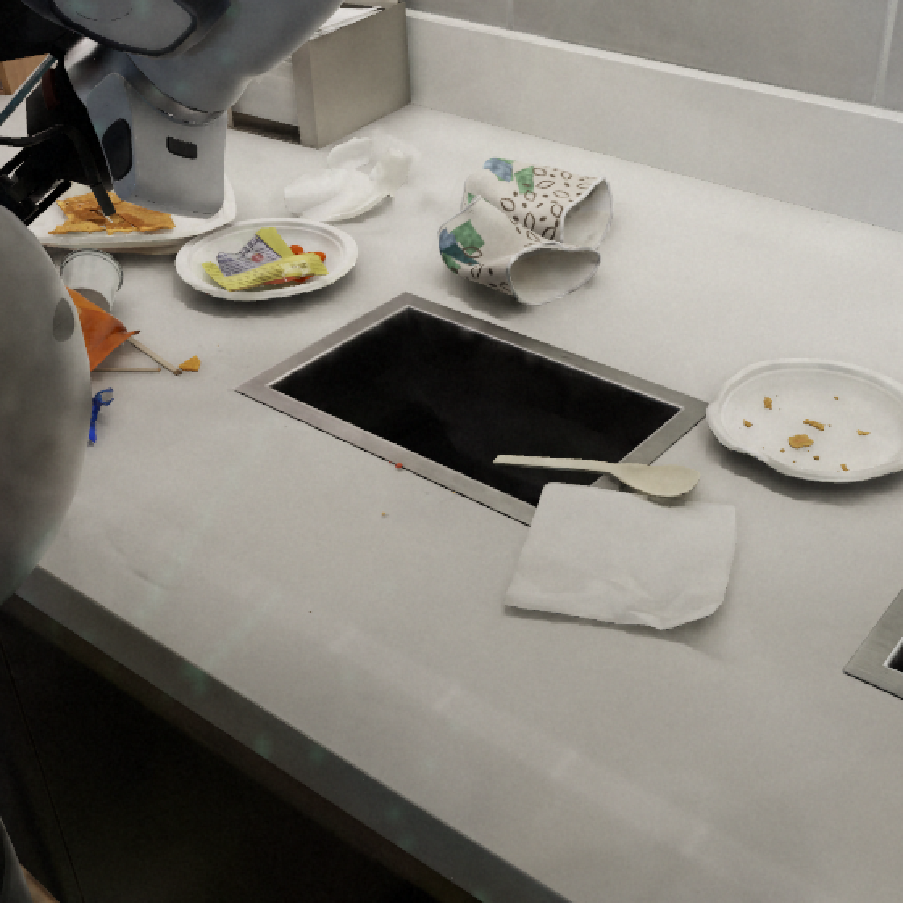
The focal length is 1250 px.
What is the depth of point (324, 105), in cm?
127.0
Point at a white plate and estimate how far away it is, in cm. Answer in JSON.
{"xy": [805, 384], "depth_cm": 88.9}
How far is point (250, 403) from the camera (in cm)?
88.1
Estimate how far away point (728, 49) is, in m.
1.153
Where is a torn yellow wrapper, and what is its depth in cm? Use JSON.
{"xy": [265, 268], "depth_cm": 102.4}
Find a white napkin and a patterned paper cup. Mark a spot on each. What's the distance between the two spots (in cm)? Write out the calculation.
White napkin: at (673, 540), depth ≈ 74.5 cm
Patterned paper cup: at (491, 237), depth ≈ 101.6 cm
Difference in the image plane ≈ 25.2 cm
Depth difference = 101.6 − 74.5 = 27.1 cm
Total distance = √(difference in the image plane² + depth difference²) = √(25.2² + 27.1²) = 37.0 cm
